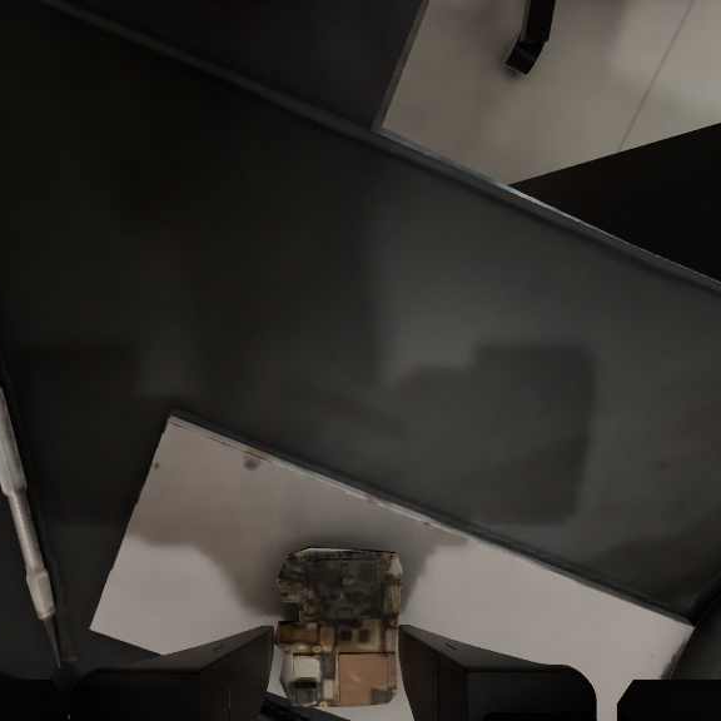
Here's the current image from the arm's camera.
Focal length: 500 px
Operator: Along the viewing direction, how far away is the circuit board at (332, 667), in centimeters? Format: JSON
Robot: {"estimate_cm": 18.4}
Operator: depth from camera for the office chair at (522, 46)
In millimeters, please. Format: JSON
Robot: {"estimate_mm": 758}
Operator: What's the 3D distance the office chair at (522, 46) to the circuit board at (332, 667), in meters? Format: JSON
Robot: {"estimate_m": 0.866}
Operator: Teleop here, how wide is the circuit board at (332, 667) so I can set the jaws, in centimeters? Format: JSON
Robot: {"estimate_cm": 4.3}
